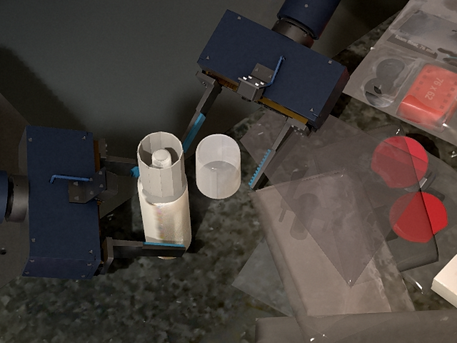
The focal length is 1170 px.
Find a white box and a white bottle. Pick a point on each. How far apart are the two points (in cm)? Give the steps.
White box: pixel (445, 296), depth ≈ 128.8 cm
White bottle: pixel (165, 199), depth ≈ 120.7 cm
Offset across the image ≈ 32.4 cm
Depth offset = 128.8 − 120.7 = 8.1 cm
Straight-line distance = √(offset across the image² + depth offset²) = √(32.4² + 8.1²) = 33.4 cm
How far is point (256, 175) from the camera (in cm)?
132.8
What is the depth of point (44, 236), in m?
1.181
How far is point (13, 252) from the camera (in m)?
1.779
